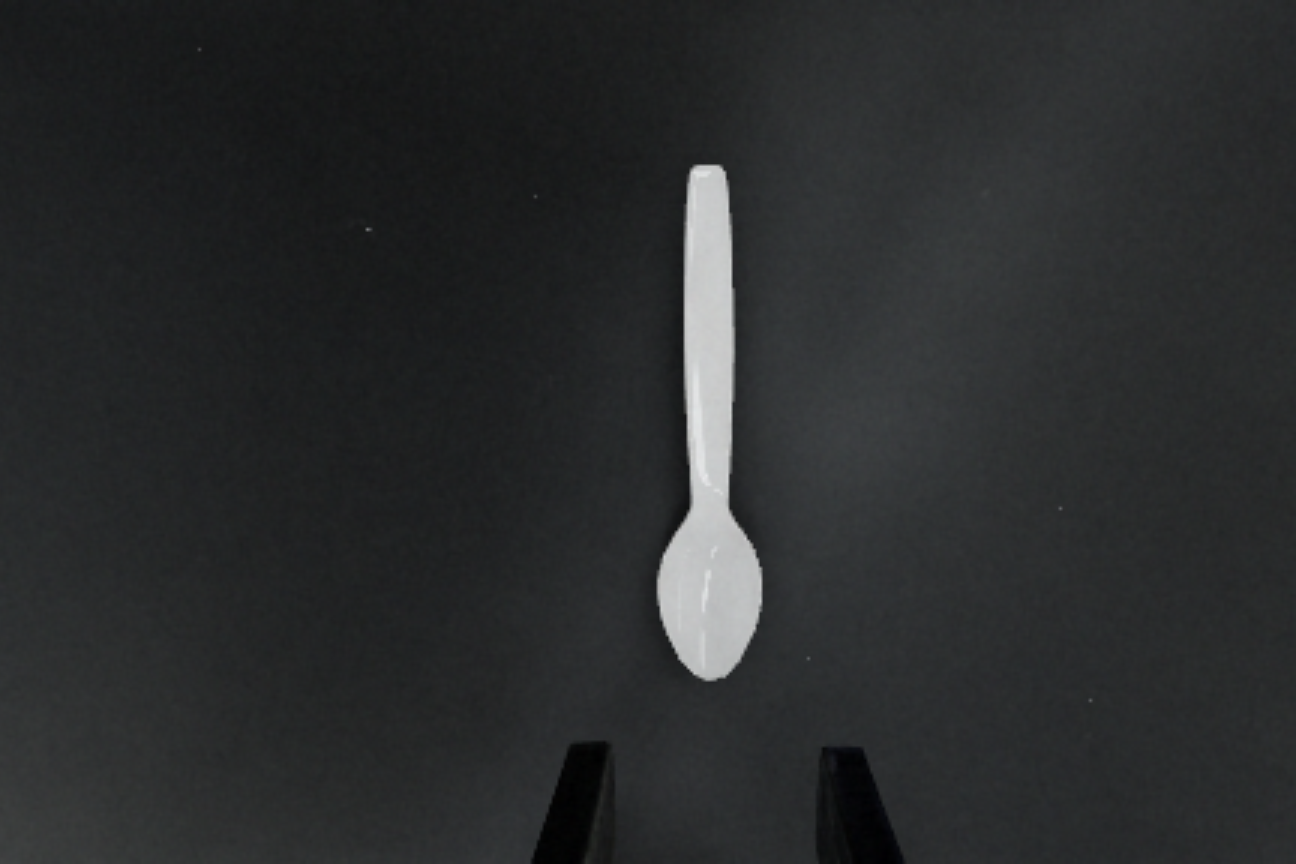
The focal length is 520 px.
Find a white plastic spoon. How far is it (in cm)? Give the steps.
Pixel: (694, 598)
Endpoints: (709, 165), (709, 681)
Span in pixels = 681 - 165 = 516 px
Real span ≈ 14.8 cm
Depth = focal length · real span / span in pixels = 520 · 14.8 / 516 = 14.9 cm
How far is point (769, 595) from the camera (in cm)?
16.7
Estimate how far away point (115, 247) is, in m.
0.14
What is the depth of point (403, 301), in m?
0.14
